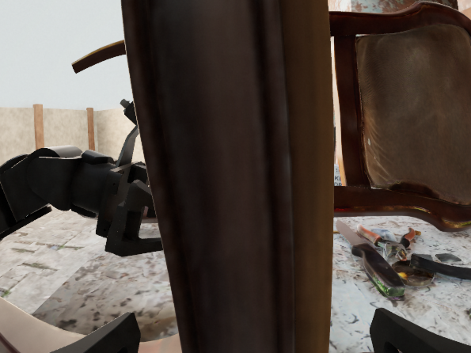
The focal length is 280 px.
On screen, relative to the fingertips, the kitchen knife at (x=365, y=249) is higher.
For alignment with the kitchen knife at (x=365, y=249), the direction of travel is right.
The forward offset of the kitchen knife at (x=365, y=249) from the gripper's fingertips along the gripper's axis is 290 mm.
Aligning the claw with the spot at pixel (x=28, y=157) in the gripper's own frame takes 235 mm left and 45 mm up.
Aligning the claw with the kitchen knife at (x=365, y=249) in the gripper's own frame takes 187 mm right and 141 mm down.
